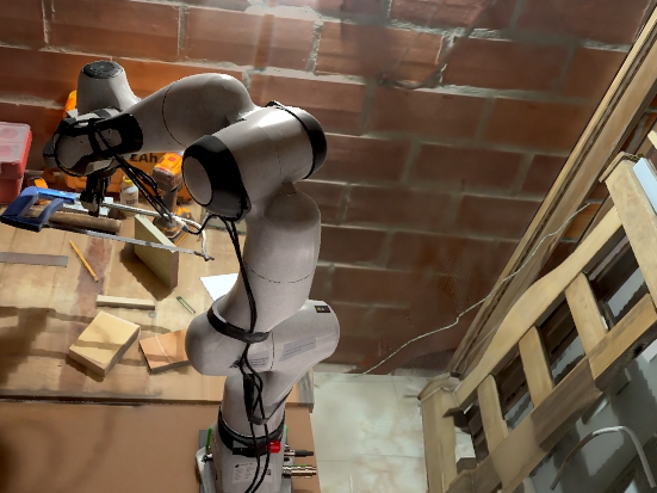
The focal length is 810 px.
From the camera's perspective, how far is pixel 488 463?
2175 mm

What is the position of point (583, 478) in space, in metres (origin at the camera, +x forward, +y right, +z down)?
(2.291, 0.714, 0.647)

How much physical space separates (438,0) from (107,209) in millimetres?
937

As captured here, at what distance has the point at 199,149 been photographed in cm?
106.0

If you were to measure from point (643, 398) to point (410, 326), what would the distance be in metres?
0.758

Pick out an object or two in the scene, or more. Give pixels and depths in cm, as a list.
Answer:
- hacksaw (16, 221): 157.1 cm
- tan flat block (118, 336): 167.7 cm
- small wooden strip (106, 300): 176.6 cm
- bed headboard (448, 484): 229.3 cm

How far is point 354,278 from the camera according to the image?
2.450 metres

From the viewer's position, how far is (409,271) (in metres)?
2.447

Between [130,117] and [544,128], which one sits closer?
[130,117]

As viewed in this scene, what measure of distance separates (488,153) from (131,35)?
964 mm

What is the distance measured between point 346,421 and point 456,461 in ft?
1.405

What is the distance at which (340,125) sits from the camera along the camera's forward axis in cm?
207.7

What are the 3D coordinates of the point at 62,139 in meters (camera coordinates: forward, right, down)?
(1.338, -0.443, -0.179)

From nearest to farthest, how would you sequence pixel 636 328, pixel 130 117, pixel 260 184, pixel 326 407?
pixel 260 184 < pixel 130 117 < pixel 636 328 < pixel 326 407

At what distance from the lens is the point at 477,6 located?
74.15 inches

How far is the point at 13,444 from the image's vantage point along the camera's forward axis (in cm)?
148.7

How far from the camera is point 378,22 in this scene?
74.41 inches

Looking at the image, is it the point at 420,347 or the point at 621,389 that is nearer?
the point at 621,389
